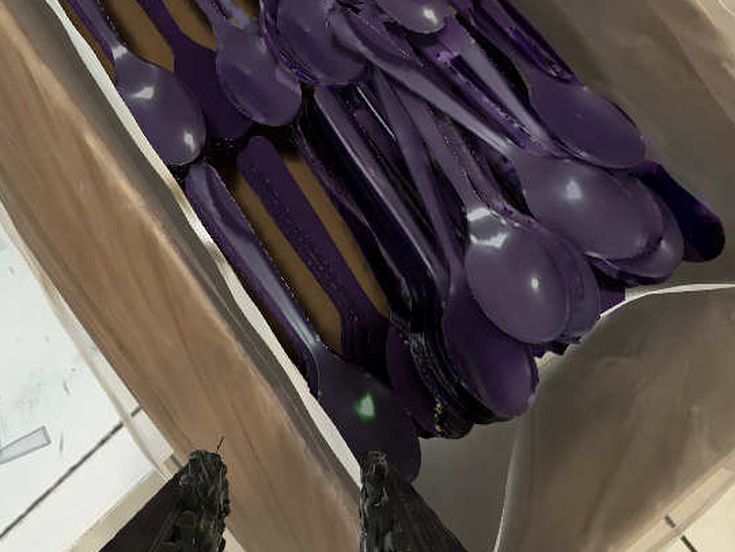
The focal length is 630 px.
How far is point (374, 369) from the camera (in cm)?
26.9
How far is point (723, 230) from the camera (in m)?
0.241
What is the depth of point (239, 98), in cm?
28.3
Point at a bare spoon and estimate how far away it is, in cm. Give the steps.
Location: (607, 229)
Endpoints: (326, 14), (642, 247)
Size in pixels = √((642 - 326)² + (247 - 14)²) = 393 px
Physical size ≈ 15.2 cm
Depth = focal length · physical size / size in pixels = 630 · 15.2 / 393 = 24.4 cm
